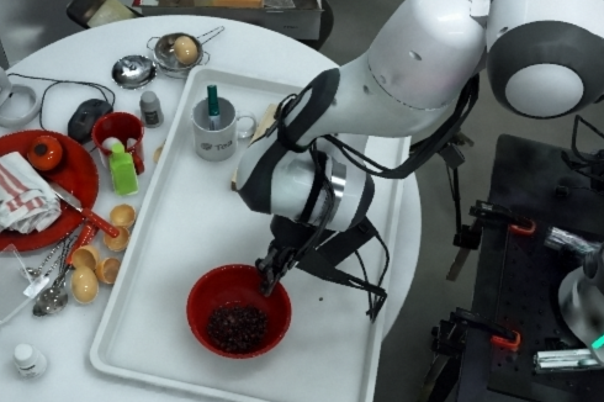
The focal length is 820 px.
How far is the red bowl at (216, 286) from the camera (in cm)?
129.0
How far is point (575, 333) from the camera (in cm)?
120.2
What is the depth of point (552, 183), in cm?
139.7
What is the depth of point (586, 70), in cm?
72.7
